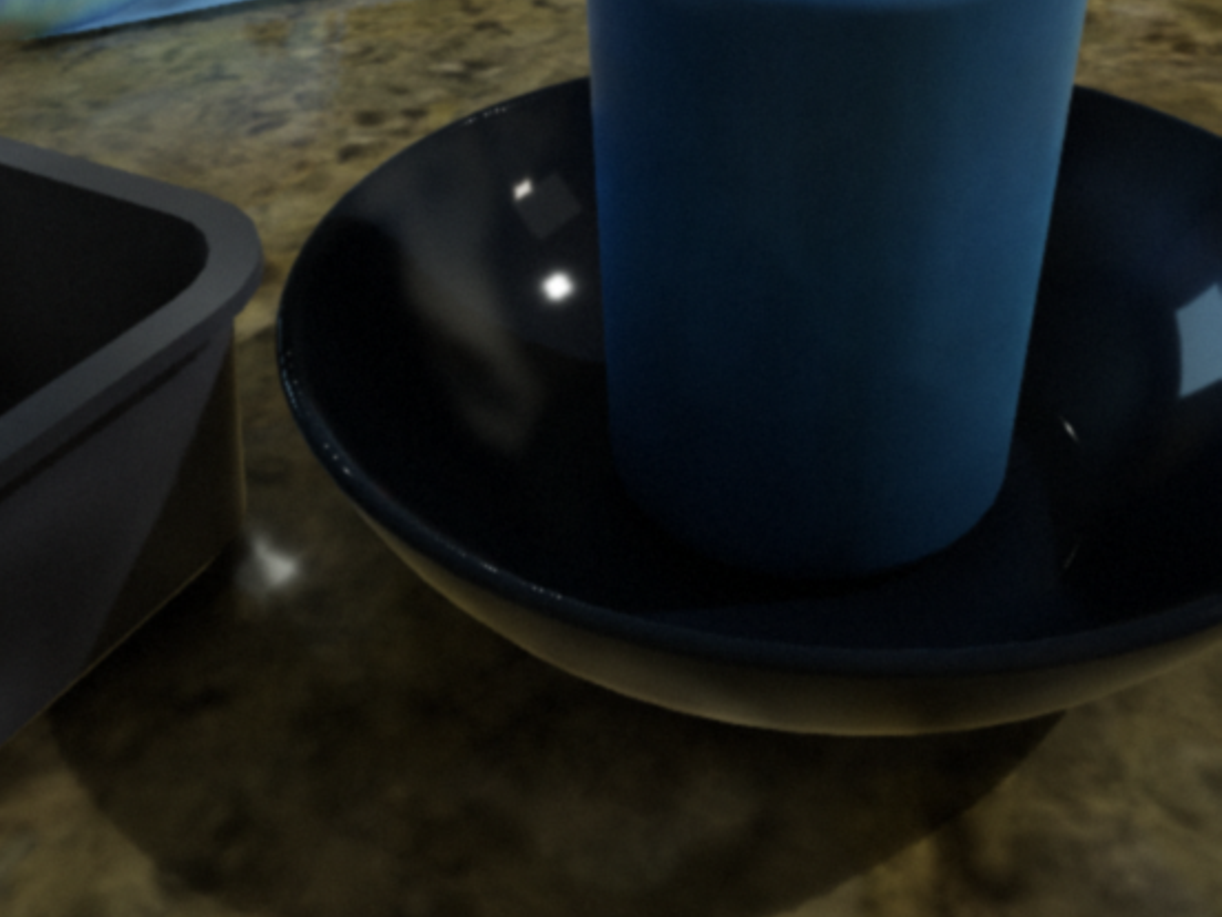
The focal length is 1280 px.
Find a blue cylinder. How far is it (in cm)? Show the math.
Location: (846, 244)
Opposite edges: (597, 224), (1053, 199)
Apparent size = sqrt((1053 - 597)**2 + (224 - 199)**2) = 457 px
True size ~ 5.6 cm
Distance = focal length * true size / apparent size = 1280 * 5.6 / 457 = 15.7 cm
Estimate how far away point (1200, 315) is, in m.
0.196
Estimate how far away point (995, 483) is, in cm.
18.2
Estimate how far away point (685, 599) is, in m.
0.180
